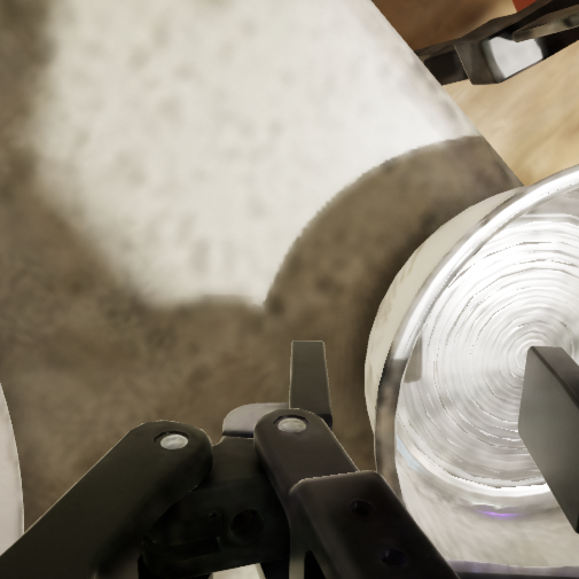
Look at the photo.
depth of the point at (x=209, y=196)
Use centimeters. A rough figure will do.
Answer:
18
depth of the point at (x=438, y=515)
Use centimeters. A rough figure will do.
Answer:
20
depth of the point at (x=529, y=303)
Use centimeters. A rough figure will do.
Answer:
20
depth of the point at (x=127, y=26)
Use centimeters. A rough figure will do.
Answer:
17
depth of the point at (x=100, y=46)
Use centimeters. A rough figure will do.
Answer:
17
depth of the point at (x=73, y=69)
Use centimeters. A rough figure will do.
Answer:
17
